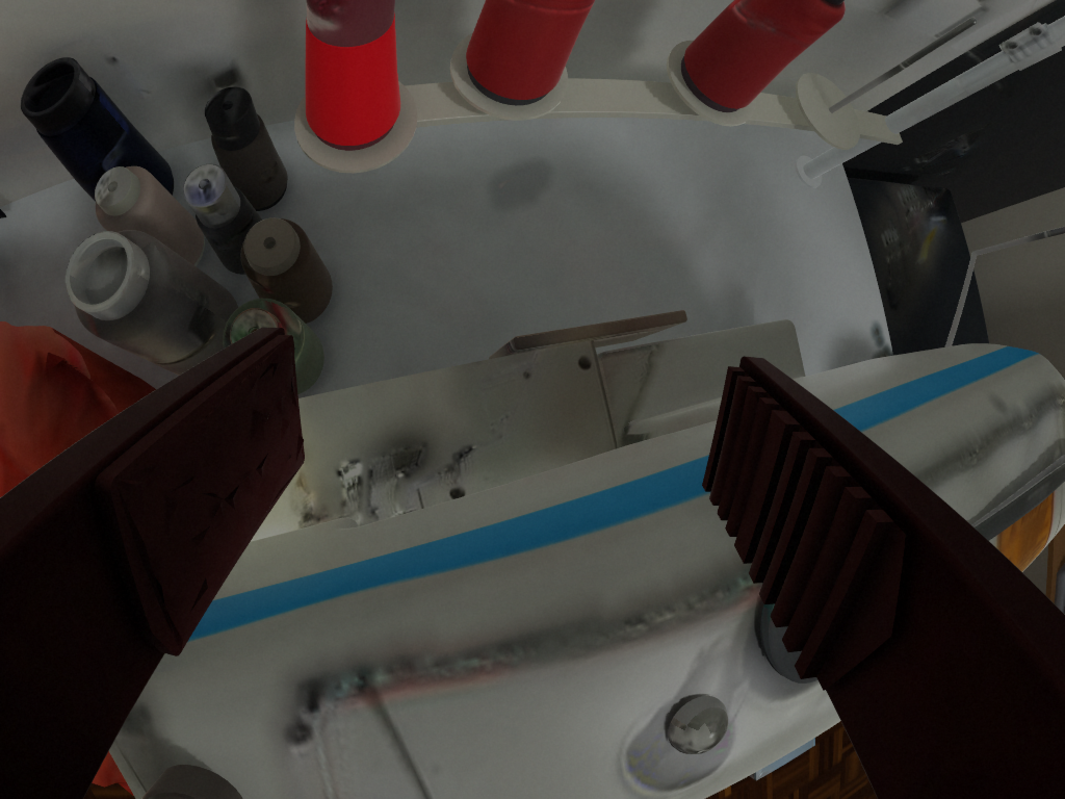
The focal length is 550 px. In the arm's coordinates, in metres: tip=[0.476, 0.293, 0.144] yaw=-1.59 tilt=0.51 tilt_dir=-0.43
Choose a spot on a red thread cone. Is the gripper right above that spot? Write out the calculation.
Red thread cone: at (755, 49)
Where the gripper would land: (417, 427)
Gap right in the image ≈ 0.156 m
Gap up in the image ≈ 0.221 m
Image right, in the arm's axes = (cos(yaw), sin(yaw)) = (cos(-1.59), sin(-1.59)) = (-0.019, -1.000)
Image up, in the arm's axes = (-sin(yaw), cos(yaw)) = (1.000, -0.019)
Move = gap right × image right + gap up × image up = 0.156 × (-0.019, -1.000) + 0.221 × (1.000, -0.019) = (0.218, -0.160) m
Target = tip + move = (0.476, 0.293) + (0.218, -0.160) = (0.694, 0.133) m
Distance to move = √(0.218² + (-0.160)²) = 0.270 m
Lined up (within 0.02 m)? 0.270 ≥ 0.02, so no
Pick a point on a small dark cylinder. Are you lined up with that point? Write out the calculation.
Small dark cylinder: at (235, 150)
Where the gripper would land: (417, 427)
Gap right in the image ≈ -0.139 m
Gap up in the image ≈ 0.170 m
Image right, in the arm's axes = (cos(yaw), sin(yaw)) = (cos(-1.59), sin(-1.59)) = (-0.019, -1.000)
Image up, in the arm's axes = (-sin(yaw), cos(yaw)) = (1.000, -0.019)
Move = gap right × image right + gap up × image up = -0.139 × (-0.019, -1.000) + 0.170 × (1.000, -0.019) = (0.173, 0.136) m
Target = tip + move = (0.476, 0.293) + (0.173, 0.136) = (0.649, 0.429) m
Distance to move = √(0.173² + 0.136²) = 0.220 m
Lined up (within 0.02 m)? 0.220 ≥ 0.02, so no
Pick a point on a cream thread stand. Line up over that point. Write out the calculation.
Cream thread stand: at (679, 103)
Where the gripper would land: (417, 427)
Gap right in the image ≈ 0.155 m
Gap up in the image ≈ 0.234 m
Image right, in the arm's axes = (cos(yaw), sin(yaw)) = (cos(-1.59), sin(-1.59)) = (-0.019, -1.000)
Image up, in the arm's axes = (-sin(yaw), cos(yaw)) = (1.000, -0.019)
Move = gap right × image right + gap up × image up = 0.155 × (-0.019, -1.000) + 0.234 × (1.000, -0.019) = (0.231, -0.159) m
Target = tip + move = (0.476, 0.293) + (0.231, -0.159) = (0.707, 0.134) m
Distance to move = √(0.231² + (-0.159)²) = 0.280 m
Lined up to begin with (within 0.02 m)? 0.280 ≥ 0.02, so no
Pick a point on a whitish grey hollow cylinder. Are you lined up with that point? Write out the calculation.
Whitish grey hollow cylinder: at (182, 300)
Where the gripper would land: (417, 427)
Gap right in the image ≈ -0.141 m
Gap up in the image ≈ 0.060 m
Image right, in the arm's axes = (cos(yaw), sin(yaw)) = (cos(-1.59), sin(-1.59)) = (-0.019, -1.000)
Image up, in the arm's axes = (-sin(yaw), cos(yaw)) = (1.000, -0.019)
Move = gap right × image right + gap up × image up = -0.141 × (-0.019, -1.000) + 0.060 × (1.000, -0.019) = (0.063, 0.140) m
Target = tip + move = (0.476, 0.293) + (0.063, 0.140) = (0.539, 0.433) m
Distance to move = √(0.063² + 0.140²) = 0.154 m
Lined up (within 0.02 m)? 0.154 ≥ 0.02, so no
